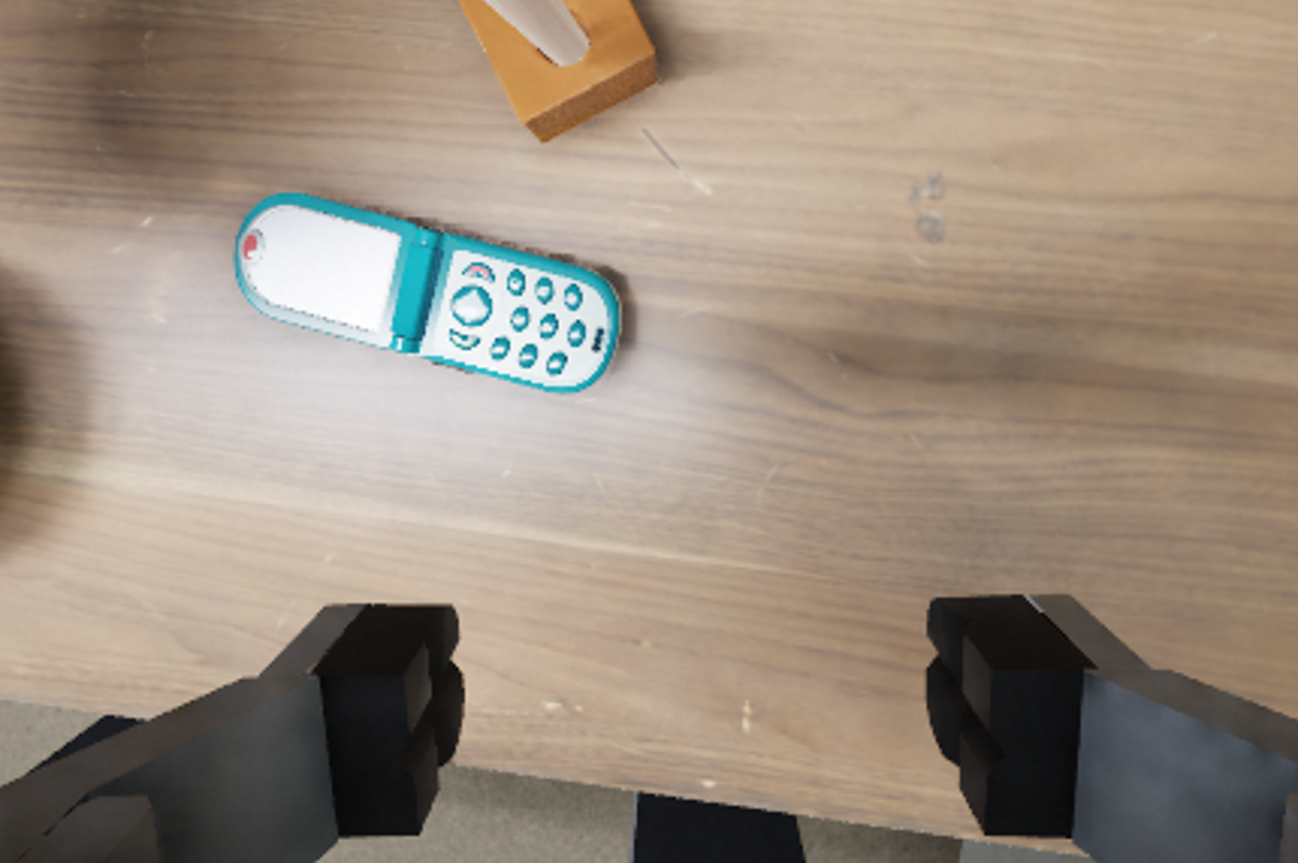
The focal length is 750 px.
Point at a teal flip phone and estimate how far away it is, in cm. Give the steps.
Pixel: (496, 291)
Edges: (235, 243), (618, 344)
Apparent size = √((618 - 235)² + (344 - 243)²) = 396 px
Physical size ≈ 15.9 cm
Distance = focal length × physical size / apparent size = 750 × 15.9 / 396 = 30.1 cm
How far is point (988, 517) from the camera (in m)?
0.312
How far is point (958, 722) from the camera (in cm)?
8.1
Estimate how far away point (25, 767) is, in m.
1.309
